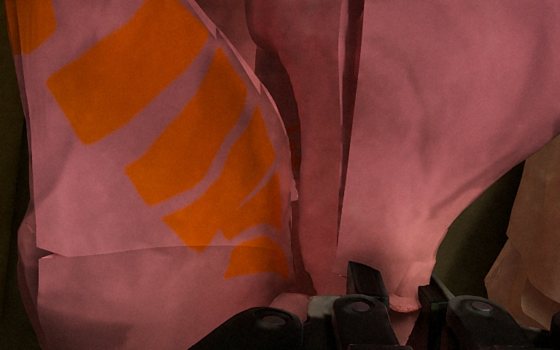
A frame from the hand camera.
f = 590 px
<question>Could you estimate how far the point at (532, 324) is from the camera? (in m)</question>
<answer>0.352m</answer>
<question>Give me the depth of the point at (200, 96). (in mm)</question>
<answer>154mm</answer>
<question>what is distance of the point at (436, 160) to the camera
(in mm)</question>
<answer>141mm</answer>
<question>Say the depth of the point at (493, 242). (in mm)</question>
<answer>417mm</answer>
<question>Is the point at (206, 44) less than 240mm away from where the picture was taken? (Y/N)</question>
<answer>Y</answer>
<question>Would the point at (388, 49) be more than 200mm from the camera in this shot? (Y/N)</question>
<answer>N</answer>
